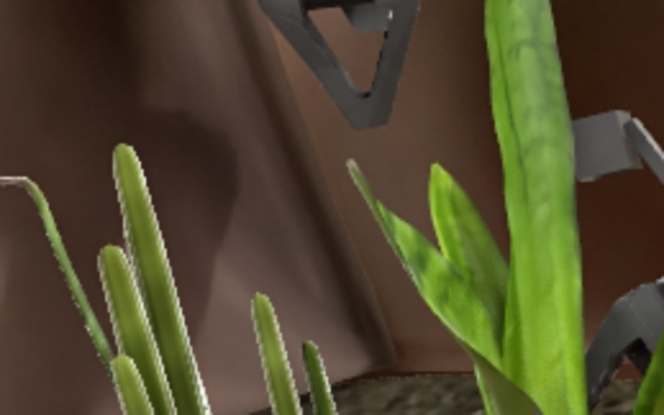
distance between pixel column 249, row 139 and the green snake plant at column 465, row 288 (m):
0.37
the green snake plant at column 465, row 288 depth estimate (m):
1.52
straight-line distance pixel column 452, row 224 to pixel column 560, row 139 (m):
0.06
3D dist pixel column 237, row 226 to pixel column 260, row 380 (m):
0.09
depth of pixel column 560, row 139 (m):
1.56
